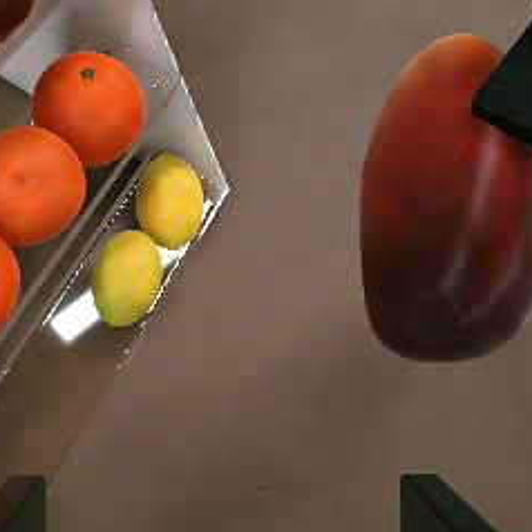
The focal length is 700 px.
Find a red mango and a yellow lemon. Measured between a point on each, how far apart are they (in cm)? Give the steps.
Red mango: at (488, 240), depth: about 16.3 cm
Yellow lemon: at (139, 285), depth: about 52.8 cm
Difference in the image plane: about 12.4 cm
Depth difference = 52.8 - 16.3 = 36.5 cm
Straight-line distance = sqrt(difference in the image plane^2 + depth difference^2) = sqrt(12.4^2 + 36.5^2) = 38.5 cm
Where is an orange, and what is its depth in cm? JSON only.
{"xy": [39, 168], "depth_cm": 41.4}
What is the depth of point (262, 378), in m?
0.58
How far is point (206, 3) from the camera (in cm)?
76.1
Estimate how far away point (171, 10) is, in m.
0.74
